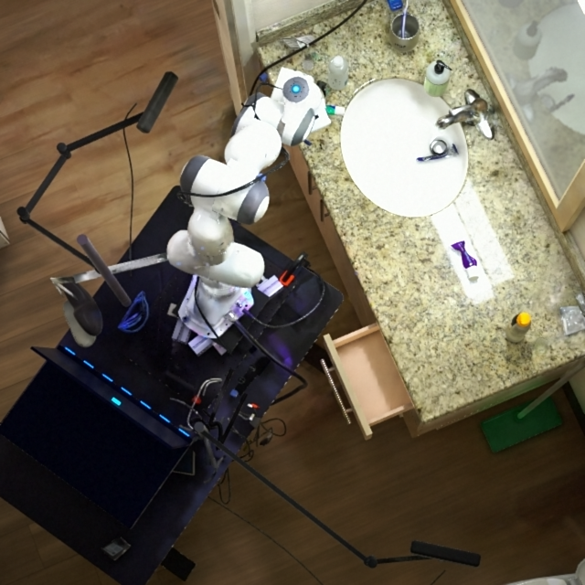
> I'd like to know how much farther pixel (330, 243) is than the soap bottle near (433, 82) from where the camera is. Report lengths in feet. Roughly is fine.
Pixel (330, 243) sits 2 ft further back.
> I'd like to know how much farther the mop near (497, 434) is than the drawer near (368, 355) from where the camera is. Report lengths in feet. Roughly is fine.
The mop near (497, 434) sits 2 ft further back.
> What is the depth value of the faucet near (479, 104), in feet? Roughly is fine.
12 ft.
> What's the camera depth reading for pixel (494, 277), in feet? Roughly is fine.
Looks like 12 ft.
